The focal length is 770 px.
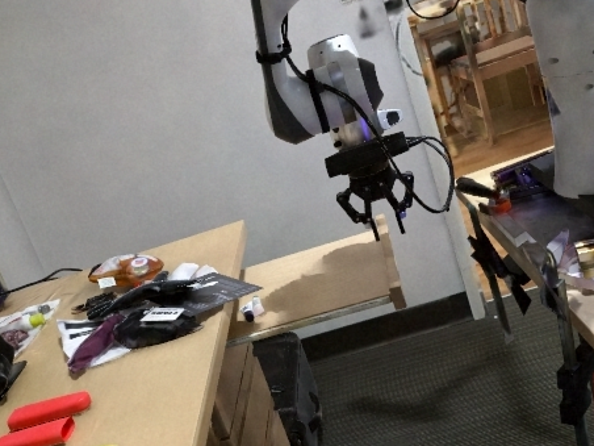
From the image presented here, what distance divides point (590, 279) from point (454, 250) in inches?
67.34

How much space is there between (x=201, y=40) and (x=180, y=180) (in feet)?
1.43

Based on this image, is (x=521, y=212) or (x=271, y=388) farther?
(x=271, y=388)

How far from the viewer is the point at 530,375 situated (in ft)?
7.07

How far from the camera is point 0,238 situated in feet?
7.43

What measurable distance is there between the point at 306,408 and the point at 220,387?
83.4 centimetres

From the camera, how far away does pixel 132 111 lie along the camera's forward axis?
92.16 inches

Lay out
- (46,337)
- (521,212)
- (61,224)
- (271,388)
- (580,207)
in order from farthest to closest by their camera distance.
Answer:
1. (61,224)
2. (271,388)
3. (46,337)
4. (521,212)
5. (580,207)

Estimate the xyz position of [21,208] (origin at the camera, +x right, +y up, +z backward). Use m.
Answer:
(-0.888, 0.047, -2.432)

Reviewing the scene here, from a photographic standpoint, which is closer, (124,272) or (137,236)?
(124,272)

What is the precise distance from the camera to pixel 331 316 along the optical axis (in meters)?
1.26

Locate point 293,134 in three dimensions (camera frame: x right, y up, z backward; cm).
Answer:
(-0.6, 13.5, -118.7)

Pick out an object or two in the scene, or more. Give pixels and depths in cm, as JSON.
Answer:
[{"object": "dark purple cloth", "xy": [80, 353], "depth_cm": 116.5}, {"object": "red case", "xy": [55, 428], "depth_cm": 94.6}]

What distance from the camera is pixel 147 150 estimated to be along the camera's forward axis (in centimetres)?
237.8

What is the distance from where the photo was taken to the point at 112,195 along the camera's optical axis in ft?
7.94

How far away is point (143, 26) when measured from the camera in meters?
2.27

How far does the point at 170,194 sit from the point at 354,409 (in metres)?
0.87

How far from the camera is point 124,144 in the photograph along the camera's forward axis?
7.780 feet
